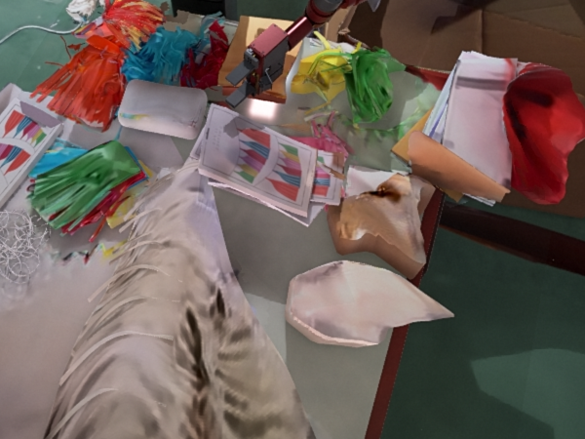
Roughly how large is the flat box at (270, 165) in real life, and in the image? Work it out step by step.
Real span: about 25.5 cm
Opposite edges: (202, 136), (312, 183)
Span in pixels = sqrt((312 - 202)^2 + (183 - 136)^2) = 120 px
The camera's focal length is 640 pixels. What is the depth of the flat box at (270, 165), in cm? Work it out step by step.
Distance = focal length * real span / span in pixels = 640 * 25.5 / 120 = 136.0 cm
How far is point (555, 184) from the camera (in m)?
1.30
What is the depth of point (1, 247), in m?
1.45
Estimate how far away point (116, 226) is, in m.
1.47
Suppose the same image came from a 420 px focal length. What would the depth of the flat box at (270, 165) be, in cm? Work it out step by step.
Distance = focal length * real span / span in pixels = 420 * 25.5 / 120 = 89.2 cm
